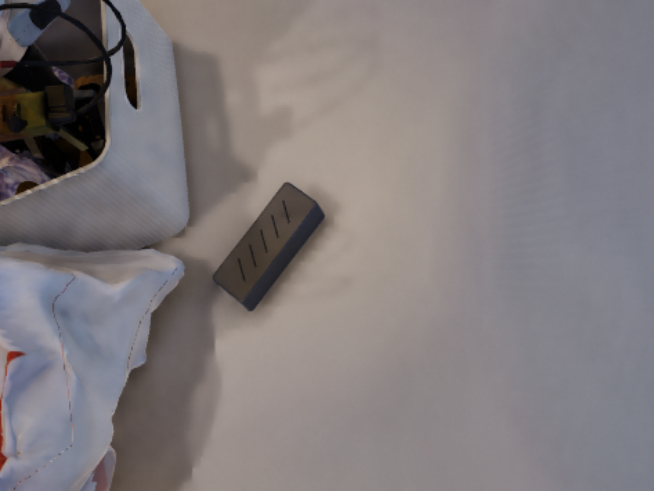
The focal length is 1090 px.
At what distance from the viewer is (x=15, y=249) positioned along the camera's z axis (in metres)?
1.08

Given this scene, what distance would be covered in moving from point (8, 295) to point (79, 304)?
0.07 m

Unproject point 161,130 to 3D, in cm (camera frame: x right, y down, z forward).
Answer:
(-17.4, -12.1, 114.8)

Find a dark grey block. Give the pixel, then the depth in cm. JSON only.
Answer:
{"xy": [275, 235], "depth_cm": 106.7}

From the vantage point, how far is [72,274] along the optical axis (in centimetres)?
101.1

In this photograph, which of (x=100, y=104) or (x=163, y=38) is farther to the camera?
(x=163, y=38)

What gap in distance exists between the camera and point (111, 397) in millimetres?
1013

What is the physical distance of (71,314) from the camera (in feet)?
3.31

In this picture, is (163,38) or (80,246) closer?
(80,246)

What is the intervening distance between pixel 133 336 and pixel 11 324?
13.9 cm

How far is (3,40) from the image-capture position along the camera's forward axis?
3.253ft

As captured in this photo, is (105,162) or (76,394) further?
(105,162)

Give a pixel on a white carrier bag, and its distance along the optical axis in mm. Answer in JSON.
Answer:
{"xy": [61, 316], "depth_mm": 999}

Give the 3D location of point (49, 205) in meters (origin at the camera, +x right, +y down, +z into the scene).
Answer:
(-0.270, -0.039, 1.062)

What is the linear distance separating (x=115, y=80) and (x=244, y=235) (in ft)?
0.65

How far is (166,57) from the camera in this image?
48.69 inches

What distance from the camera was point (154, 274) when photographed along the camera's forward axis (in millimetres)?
1066

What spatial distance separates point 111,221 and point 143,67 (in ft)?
0.57

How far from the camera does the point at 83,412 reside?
954mm
